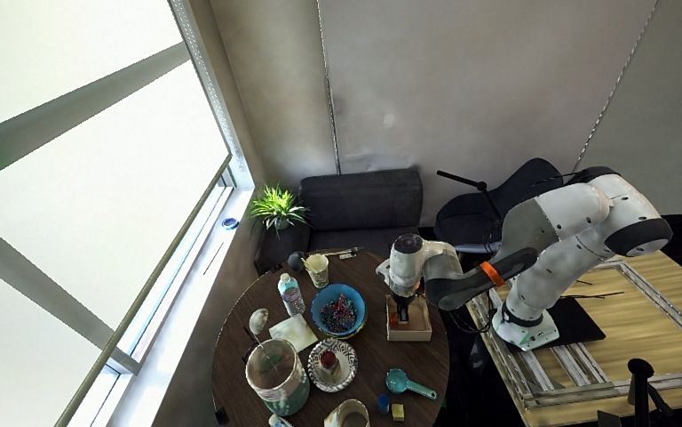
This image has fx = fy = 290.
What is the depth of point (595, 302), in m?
1.218
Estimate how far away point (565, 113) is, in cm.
188.6
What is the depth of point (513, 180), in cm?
214.2
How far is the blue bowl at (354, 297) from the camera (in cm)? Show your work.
Real span ≈ 17.5 cm
Edge pixels: (311, 310), (365, 310)
Span in the image = 365 - 311 = 54 px
Depth = focal length * real span / span in the image = 290 * 17.5 / 54 = 94.0 cm
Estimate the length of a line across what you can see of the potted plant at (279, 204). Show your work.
Real span ≈ 33.9 cm
Edge pixels: (278, 183), (282, 229)
Span in the image = sqrt((282 - 278)^2 + (229 - 183)^2) = 46 px
